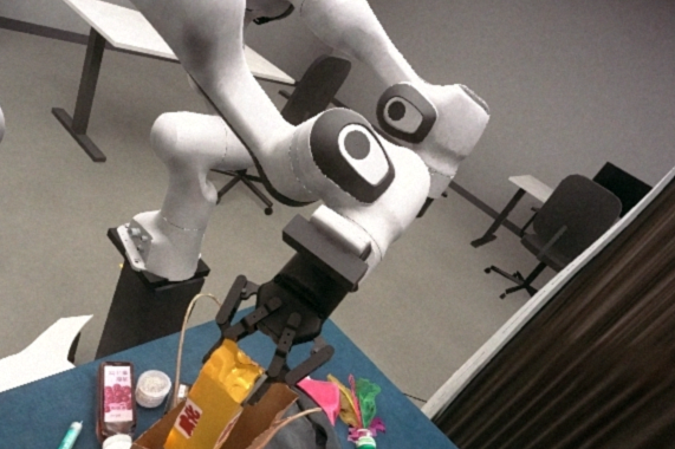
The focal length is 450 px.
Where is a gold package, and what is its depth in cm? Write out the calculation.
Position in the image: (189, 440)
Endpoints: (188, 395), (236, 421)
Apparent size = sqrt((236 - 188)^2 + (421 - 395)^2) = 55 px
Real size: about 5.9 cm
Depth = focal length * real size / apparent size = 450 * 5.9 / 55 = 48.3 cm
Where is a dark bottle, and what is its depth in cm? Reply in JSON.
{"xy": [118, 397], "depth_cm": 74.8}
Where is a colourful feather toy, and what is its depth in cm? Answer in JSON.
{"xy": [352, 409], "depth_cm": 98.5}
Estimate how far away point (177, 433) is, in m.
0.496
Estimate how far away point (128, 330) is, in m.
1.142
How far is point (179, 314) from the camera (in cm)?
116.9
